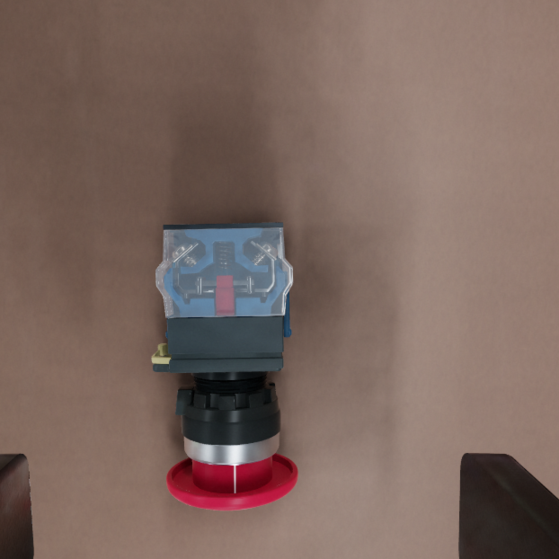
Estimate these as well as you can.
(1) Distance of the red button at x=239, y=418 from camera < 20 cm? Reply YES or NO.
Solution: YES
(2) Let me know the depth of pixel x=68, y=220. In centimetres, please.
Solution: about 16.3 cm
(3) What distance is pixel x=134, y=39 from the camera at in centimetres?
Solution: about 15.9 cm
